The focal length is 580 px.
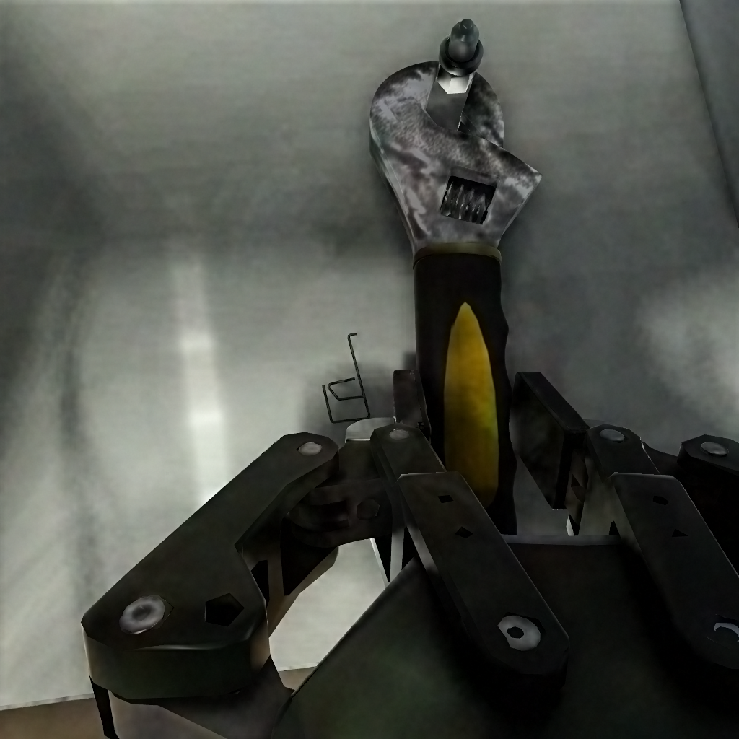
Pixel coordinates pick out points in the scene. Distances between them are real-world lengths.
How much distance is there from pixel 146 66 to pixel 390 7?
0.092m

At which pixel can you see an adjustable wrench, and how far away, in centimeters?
(452, 320), 16.6 centimeters

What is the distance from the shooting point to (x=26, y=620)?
0.172 m

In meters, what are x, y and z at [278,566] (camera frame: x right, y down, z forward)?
(-0.016, 0.035, 0.103)

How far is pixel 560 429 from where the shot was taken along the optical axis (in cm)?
13.3

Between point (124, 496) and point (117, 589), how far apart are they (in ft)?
0.355

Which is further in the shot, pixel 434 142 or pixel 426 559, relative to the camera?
pixel 434 142

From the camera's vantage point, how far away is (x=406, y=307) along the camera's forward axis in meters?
0.193

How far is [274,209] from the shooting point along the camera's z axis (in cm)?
19.9

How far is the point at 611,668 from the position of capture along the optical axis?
0.072 meters

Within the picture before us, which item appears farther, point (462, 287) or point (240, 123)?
point (240, 123)

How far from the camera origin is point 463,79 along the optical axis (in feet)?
0.625

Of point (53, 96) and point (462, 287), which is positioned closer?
point (462, 287)

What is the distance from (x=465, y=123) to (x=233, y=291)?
93mm

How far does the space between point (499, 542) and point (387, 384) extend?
0.350ft

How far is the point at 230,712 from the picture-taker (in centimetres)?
7.3

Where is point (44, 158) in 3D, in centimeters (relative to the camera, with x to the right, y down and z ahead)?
(-11.3, -7.3, 20.1)

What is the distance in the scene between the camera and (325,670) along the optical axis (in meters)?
0.071
